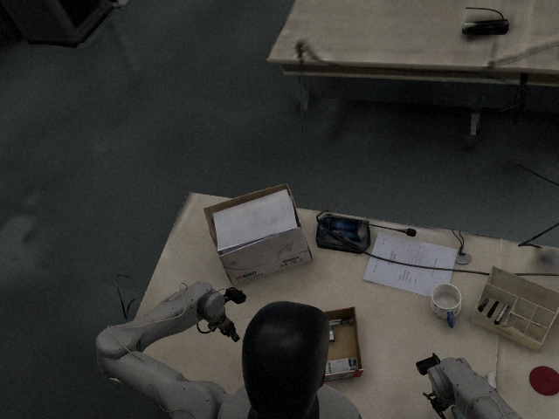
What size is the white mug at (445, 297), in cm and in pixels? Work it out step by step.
True size ≈ 11.7 cm
Edge pixels: (444, 318), (447, 283)
Apparent size = √((447 - 444)² + (318 - 283)²) = 35 px
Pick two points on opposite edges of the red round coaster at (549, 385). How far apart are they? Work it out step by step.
True size ≈ 9.1 cm
Edge pixels: (544, 365), (544, 395)
Apparent size = 395 - 365 = 30 px
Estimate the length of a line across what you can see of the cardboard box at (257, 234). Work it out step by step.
True size ≈ 32.3 cm
Edge pixels: (244, 194), (270, 274)
Apparent size = √((270 - 244)² + (274 - 194)²) = 84 px
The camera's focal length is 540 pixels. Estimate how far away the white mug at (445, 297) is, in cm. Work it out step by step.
Depth = focal length × true size / apparent size = 540 × 11.7 / 35 = 180.5 cm
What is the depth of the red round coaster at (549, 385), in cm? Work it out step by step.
Depth = focal length × true size / apparent size = 540 × 9.1 / 30 = 163.8 cm
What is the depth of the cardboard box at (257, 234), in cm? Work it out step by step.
Depth = focal length × true size / apparent size = 540 × 32.3 / 84 = 207.6 cm
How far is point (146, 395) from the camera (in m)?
1.35
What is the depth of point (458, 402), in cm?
132.8
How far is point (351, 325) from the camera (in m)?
1.91
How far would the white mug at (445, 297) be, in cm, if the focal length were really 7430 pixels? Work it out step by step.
Depth = focal length × true size / apparent size = 7430 × 11.7 / 35 = 2483.7 cm
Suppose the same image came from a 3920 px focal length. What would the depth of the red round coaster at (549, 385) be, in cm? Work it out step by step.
Depth = focal length × true size / apparent size = 3920 × 9.1 / 30 = 1189.1 cm
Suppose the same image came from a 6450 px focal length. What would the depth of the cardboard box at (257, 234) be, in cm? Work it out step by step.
Depth = focal length × true size / apparent size = 6450 × 32.3 / 84 = 2480.2 cm
